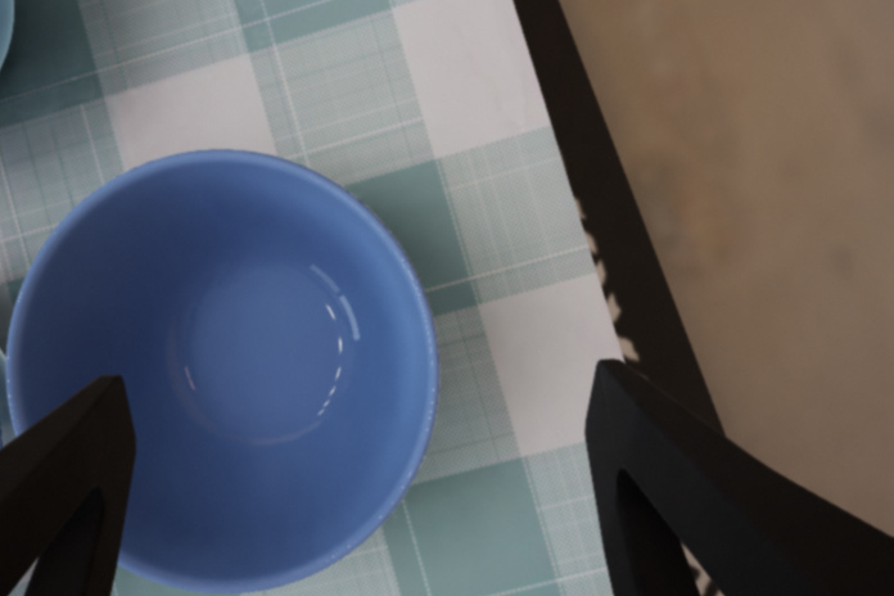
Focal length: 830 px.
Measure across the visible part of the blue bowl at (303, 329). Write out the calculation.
Physical size ~ 17.1 cm
Opposite edges: (91, 192), (365, 539)
Apparent size = sqrt((365 - 91)**2 + (539 - 192)**2) = 442 px
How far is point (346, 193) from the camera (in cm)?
31.2
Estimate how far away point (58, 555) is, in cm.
10.1
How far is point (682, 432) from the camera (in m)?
0.089
